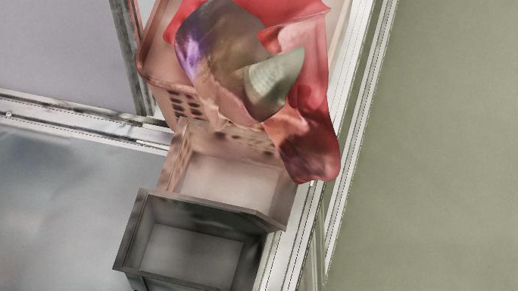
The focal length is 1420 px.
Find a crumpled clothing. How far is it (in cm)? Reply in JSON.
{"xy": [254, 76], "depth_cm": 186.6}
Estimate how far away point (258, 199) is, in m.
2.028
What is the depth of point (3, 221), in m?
2.042
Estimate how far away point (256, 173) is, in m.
2.050
